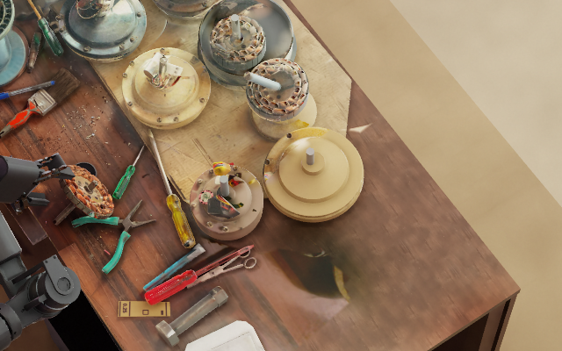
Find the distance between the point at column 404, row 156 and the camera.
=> 3.17 m.
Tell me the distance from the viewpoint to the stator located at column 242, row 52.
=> 3.18 m.
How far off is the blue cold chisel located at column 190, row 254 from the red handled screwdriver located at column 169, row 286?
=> 0.08 m.
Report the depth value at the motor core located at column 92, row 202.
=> 3.05 m.
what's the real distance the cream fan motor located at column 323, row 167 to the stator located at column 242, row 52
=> 0.30 m.
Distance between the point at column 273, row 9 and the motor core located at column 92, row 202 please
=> 0.57 m.
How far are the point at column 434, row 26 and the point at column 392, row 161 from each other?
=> 1.10 m.
